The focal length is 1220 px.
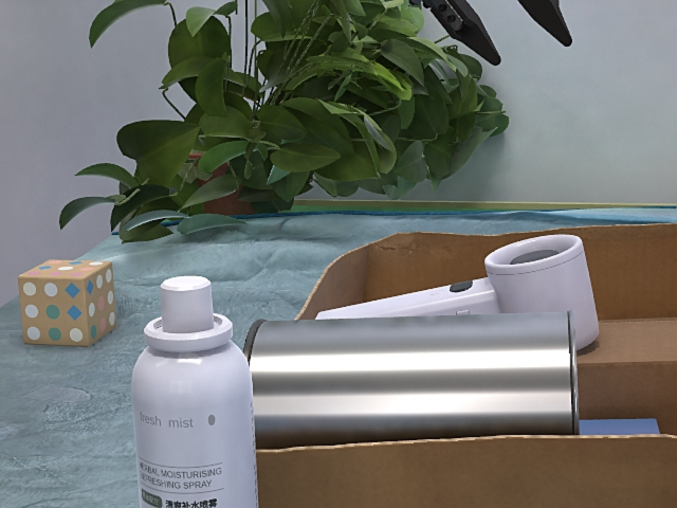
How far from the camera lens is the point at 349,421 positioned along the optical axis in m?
0.549

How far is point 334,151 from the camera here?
1102 mm

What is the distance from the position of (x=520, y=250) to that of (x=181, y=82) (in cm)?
56.9

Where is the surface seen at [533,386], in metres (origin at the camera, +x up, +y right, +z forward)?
(-0.058, 0.086, 0.536)

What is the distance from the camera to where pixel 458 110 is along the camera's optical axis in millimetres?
1380

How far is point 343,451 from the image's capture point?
1.765ft

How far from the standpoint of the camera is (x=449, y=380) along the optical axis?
0.544m

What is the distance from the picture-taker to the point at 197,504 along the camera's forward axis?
0.441 m

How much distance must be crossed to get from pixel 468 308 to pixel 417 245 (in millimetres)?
280

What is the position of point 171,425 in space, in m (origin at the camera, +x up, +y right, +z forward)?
(-0.061, -0.059, 0.434)

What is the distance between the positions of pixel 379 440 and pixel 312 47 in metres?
0.772

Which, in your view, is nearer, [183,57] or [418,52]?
[183,57]

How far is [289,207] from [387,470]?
0.800m

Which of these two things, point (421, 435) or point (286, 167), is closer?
point (421, 435)

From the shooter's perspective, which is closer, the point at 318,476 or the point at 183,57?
the point at 318,476

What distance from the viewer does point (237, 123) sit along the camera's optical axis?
1.155 m

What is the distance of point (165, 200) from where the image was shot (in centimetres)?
117.4
